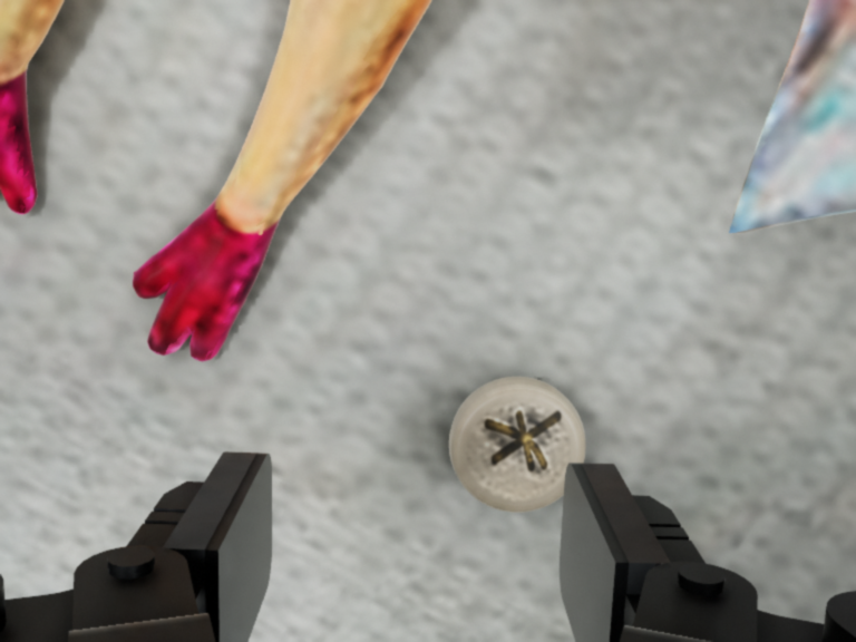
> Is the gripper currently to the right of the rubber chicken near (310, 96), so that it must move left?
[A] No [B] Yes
[B] Yes
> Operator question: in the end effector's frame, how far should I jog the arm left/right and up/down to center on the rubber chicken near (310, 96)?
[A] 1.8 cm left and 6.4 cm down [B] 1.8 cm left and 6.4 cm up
[B] 1.8 cm left and 6.4 cm up
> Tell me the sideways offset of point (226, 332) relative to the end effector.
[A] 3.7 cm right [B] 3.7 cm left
[B] 3.7 cm left
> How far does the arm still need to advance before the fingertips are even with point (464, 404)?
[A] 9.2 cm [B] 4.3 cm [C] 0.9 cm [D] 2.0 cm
[B] 4.3 cm
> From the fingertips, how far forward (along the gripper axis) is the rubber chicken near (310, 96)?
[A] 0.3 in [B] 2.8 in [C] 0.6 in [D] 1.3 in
[D] 1.3 in
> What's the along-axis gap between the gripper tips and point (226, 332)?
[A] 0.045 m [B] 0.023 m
[A] 0.045 m
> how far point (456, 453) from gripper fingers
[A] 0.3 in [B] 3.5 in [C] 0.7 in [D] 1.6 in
[D] 1.6 in
